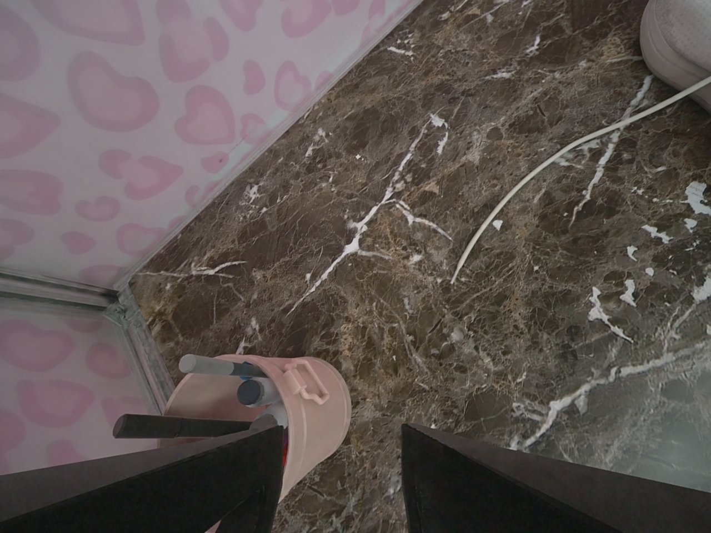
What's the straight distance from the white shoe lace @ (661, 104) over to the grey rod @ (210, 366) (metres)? Approx. 0.376 metres.
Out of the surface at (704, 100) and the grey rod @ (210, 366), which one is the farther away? The surface at (704, 100).
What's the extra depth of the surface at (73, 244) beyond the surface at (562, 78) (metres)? Approx. 0.058 metres.
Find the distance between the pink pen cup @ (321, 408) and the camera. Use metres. Approx. 0.197 metres.
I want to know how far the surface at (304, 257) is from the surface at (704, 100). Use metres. Approx. 0.387 metres.
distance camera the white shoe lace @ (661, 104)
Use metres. Approx. 0.232 metres.
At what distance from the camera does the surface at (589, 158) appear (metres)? Approx. 0.262 metres.
